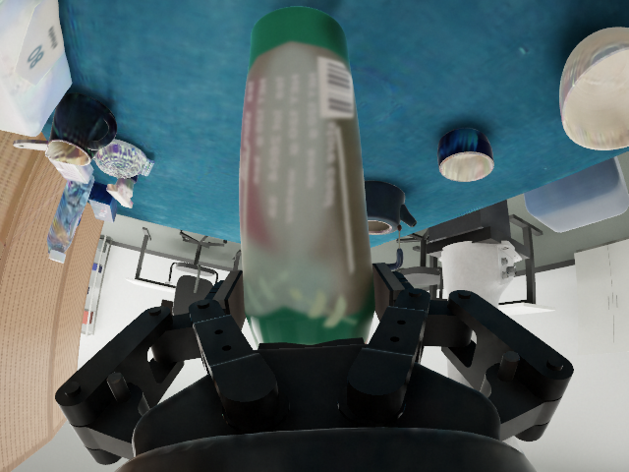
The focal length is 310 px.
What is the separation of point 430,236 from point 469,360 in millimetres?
591

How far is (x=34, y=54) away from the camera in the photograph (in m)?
0.146

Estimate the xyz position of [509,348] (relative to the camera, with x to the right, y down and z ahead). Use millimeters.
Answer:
(54, 31, 69)

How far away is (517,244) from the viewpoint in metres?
0.576

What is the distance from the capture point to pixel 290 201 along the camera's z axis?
4.74 inches

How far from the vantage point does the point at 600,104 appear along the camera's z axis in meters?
0.172

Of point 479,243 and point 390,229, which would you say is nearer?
point 390,229

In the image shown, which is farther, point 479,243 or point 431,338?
point 479,243

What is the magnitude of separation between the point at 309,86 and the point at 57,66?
0.900 ft

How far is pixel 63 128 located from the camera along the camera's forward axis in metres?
0.251

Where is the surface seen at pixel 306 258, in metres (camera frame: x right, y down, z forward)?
(-0.003, 0.009, 0.117)

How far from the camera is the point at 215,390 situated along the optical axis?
0.064m

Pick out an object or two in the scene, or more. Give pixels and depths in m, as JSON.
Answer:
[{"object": "black teapot", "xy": [384, 197], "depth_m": 0.411}, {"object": "bottle", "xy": [301, 127], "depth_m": 0.124}, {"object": "small cup", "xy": [465, 149], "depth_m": 0.265}]

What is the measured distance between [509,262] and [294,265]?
66.0cm

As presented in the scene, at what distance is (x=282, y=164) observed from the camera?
0.123 metres

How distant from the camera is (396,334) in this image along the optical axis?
0.246 feet

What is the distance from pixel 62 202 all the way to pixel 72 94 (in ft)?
0.902
